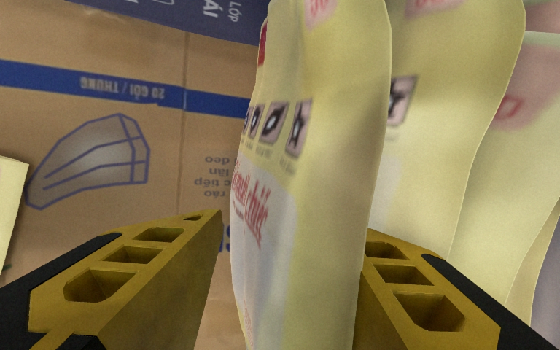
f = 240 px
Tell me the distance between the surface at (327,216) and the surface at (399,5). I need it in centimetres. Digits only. 8.4
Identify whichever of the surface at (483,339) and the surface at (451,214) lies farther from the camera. surface at (451,214)
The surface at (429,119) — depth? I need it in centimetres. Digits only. 7.7
